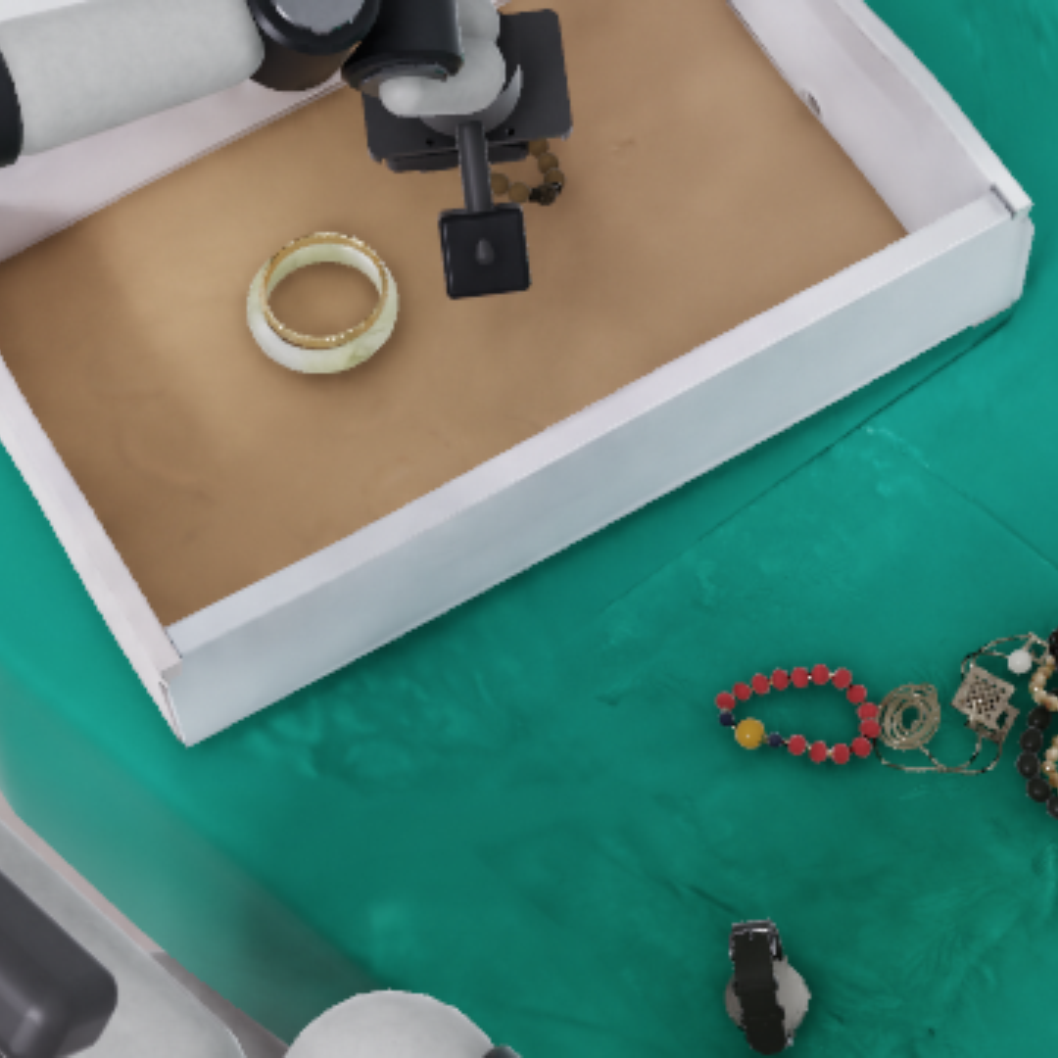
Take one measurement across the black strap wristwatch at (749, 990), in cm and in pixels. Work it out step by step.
Actual span ~ 3.6 cm
Edge pixels: (726, 1002), (793, 969)
Span in pixels = sqrt((793 - 726)**2 + (1002 - 969)**2) = 75 px
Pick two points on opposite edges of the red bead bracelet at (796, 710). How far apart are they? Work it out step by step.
Actual span ~ 7.9 cm
Edge pixels: (714, 701), (875, 719)
Span in pixels = sqrt((875 - 714)**2 + (719 - 701)**2) = 162 px
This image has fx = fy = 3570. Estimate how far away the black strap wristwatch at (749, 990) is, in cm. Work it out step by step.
Distance from the camera = focal length * actual span / span in pixels = 3570 * 3.6 / 75 = 171.4 cm
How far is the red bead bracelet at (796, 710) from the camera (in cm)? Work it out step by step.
Distance from the camera = focal length * actual span / span in pixels = 3570 * 7.9 / 162 = 174.1 cm
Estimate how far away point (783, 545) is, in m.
1.817
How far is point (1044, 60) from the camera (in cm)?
194.0
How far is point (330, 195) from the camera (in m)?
1.939
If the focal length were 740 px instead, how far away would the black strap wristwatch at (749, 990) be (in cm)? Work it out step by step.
Distance from the camera = focal length * actual span / span in pixels = 740 * 3.6 / 75 = 35.5 cm
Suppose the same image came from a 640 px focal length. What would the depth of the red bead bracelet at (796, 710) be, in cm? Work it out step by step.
Distance from the camera = focal length * actual span / span in pixels = 640 * 7.9 / 162 = 31.2 cm
